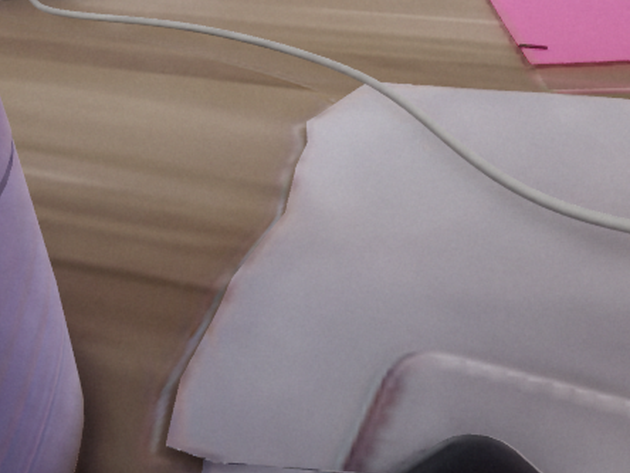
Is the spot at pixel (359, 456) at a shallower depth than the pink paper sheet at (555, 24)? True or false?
true
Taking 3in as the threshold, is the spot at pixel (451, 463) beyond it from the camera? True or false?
true
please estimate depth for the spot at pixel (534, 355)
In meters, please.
0.147m
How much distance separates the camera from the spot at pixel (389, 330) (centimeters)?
15.5cm
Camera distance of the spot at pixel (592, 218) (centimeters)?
17.8cm
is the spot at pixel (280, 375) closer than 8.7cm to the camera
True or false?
false
